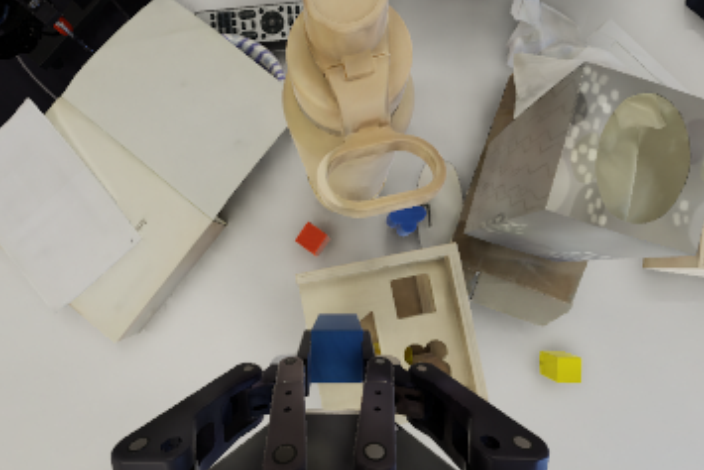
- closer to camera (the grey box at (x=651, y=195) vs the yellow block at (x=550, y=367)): the grey box
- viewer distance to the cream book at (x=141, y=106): 13.9 inches
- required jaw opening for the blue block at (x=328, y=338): 1.1 inches
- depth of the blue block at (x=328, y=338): 6.6 inches
